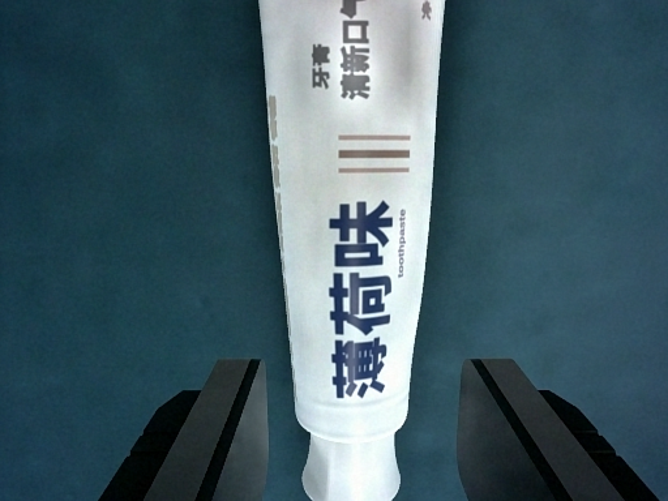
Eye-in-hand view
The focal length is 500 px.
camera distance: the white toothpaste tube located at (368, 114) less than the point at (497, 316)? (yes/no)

Yes

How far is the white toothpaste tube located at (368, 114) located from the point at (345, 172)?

1.6 centimeters

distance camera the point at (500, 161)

It's about 15.3 centimeters away.

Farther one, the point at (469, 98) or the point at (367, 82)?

That's the point at (469, 98).

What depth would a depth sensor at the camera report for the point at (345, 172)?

Around 12.8 centimeters.

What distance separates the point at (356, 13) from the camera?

12.6 centimeters.

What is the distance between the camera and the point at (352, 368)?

Looks like 13.5 centimeters.

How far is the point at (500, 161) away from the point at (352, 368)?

About 7.7 centimeters.

